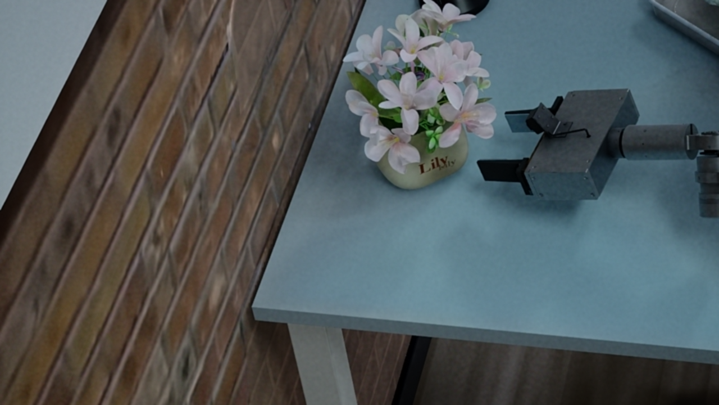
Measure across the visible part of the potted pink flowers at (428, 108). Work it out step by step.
True size: about 20.4 cm
Edge pixels: (396, 18), (452, 173)
Size in the image = sqrt((452 - 396)^2 + (173 - 18)^2) = 165 px
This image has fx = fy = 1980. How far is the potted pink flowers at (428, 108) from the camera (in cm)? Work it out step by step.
Distance = focal length * true size / size in the image = 1980 * 20.4 / 165 = 244.8 cm
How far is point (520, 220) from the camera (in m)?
2.389
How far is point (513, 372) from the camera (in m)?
3.195
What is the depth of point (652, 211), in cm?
237.0
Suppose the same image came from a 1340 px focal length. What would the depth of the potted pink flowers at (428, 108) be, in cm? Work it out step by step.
Distance = focal length * true size / size in the image = 1340 * 20.4 / 165 = 165.7 cm
